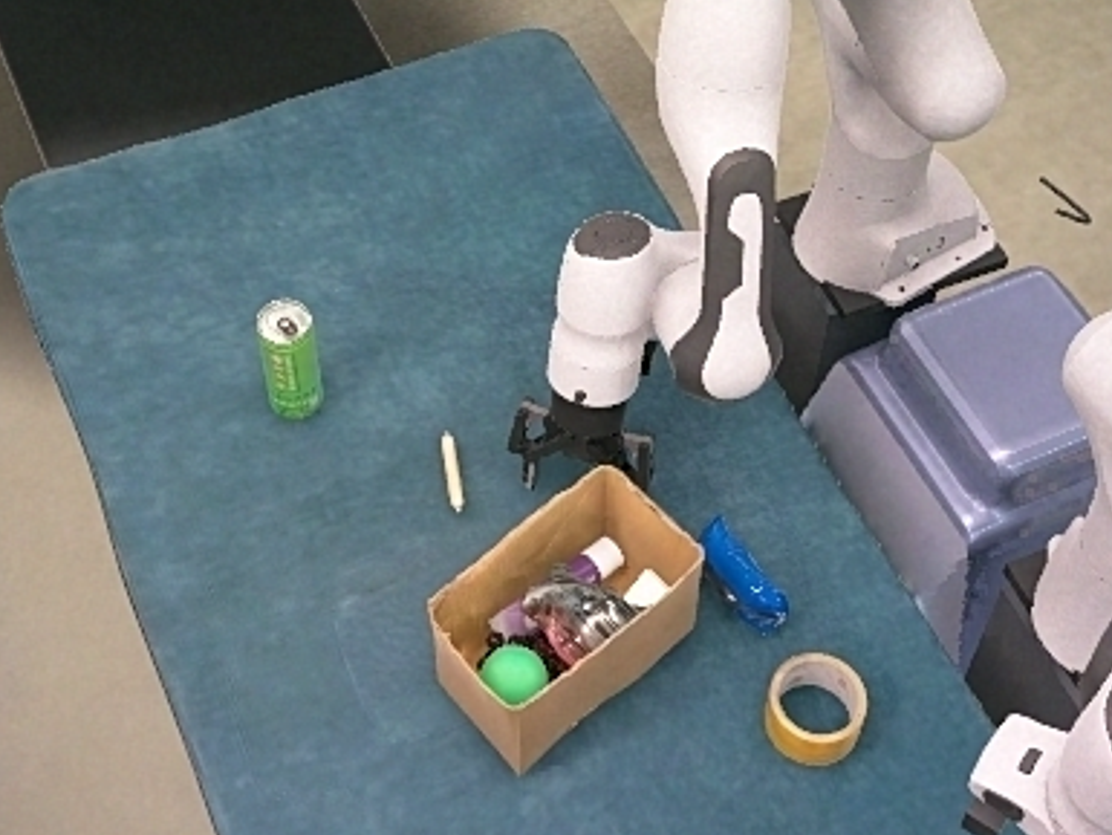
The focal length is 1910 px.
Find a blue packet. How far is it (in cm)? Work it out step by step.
Position in the image: (723, 550)
Edges: (702, 532), (776, 626)
Span in pixels = √((776 - 702)² + (626 - 532)²) = 120 px
Actual span ≈ 11.6 cm
Depth = focal length · actual span / span in pixels = 1910 · 11.6 / 120 = 184.6 cm
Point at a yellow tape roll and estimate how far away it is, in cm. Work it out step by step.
Position in the image: (810, 665)
Edges: (815, 652), (815, 765)
Span in pixels = 765 - 652 = 113 px
Actual span ≈ 10.2 cm
Depth = focal length · actual span / span in pixels = 1910 · 10.2 / 113 = 172.4 cm
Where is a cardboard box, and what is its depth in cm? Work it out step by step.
Position in the image: (622, 512)
Edges: (456, 703), (672, 523)
Span in pixels = √((672 - 456)² + (703 - 523)²) = 281 px
Actual span ≈ 26.6 cm
Depth = focal length · actual span / span in pixels = 1910 · 26.6 / 281 = 180.8 cm
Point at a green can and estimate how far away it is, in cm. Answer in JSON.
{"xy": [287, 385], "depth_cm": 198.5}
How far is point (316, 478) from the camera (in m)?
1.997
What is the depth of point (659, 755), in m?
1.797
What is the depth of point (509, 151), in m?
2.265
